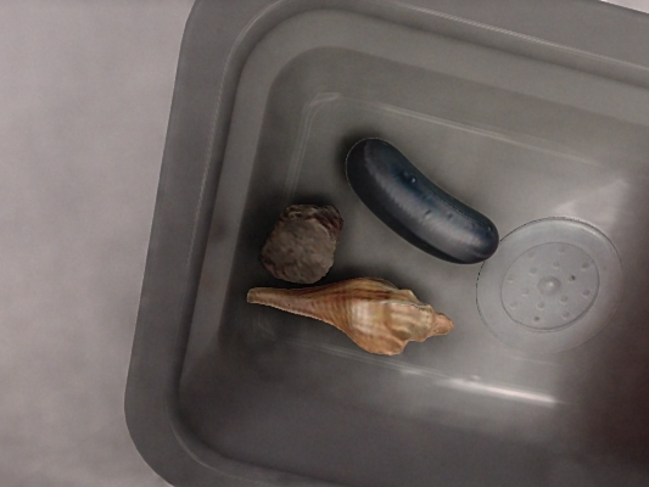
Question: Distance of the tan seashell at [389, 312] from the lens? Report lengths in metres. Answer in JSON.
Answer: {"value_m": 0.187}

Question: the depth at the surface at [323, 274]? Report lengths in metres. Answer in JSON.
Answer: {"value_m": 0.189}

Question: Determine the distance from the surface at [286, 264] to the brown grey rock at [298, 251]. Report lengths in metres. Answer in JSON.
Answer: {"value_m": 0.007}

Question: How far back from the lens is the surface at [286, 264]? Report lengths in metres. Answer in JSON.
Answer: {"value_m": 0.186}

